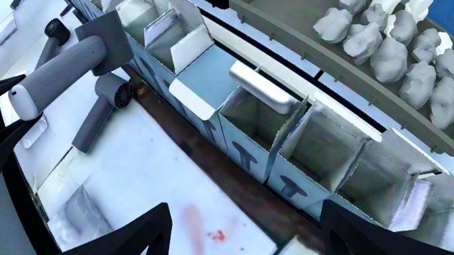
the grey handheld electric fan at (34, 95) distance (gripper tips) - 6.6 inches.
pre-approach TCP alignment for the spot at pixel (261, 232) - Right 0.9 inches, then down 8.3 inches.
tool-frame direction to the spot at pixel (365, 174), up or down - Down.
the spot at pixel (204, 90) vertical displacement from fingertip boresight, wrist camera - Up 0.4 inches.
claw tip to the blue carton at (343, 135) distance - 7.4 inches.
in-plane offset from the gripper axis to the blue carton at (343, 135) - Right 4.3 inches, then down 1.3 inches.
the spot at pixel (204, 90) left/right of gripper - Left.
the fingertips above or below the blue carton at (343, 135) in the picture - Below.
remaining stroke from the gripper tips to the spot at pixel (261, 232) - 7.1 inches.
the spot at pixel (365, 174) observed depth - 11.6 inches.
